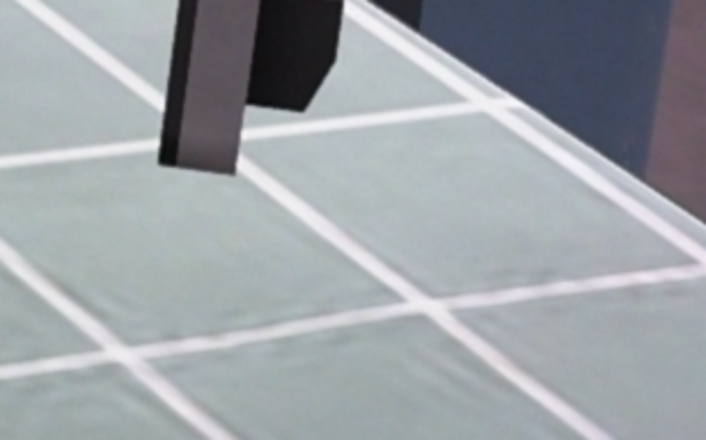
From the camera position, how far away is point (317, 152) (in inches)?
23.82

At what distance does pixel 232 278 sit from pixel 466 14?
0.653 m

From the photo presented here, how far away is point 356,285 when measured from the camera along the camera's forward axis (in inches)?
22.51

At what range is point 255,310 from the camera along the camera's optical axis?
22.14 inches

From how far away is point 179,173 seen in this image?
594mm

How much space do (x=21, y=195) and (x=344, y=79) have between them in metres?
0.059

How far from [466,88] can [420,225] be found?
0.144 feet

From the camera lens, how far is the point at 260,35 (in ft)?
1.399

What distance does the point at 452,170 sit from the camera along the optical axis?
0.605 metres

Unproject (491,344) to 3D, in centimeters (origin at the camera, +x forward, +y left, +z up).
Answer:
(56.2, -1.5, -1.4)

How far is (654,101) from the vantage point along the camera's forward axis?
50.41 inches

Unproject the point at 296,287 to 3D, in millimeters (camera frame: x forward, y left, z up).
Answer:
(569, 6, -7)

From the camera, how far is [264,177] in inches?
23.47

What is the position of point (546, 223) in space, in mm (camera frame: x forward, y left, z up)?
(594, -22, 0)

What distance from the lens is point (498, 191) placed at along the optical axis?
601 millimetres
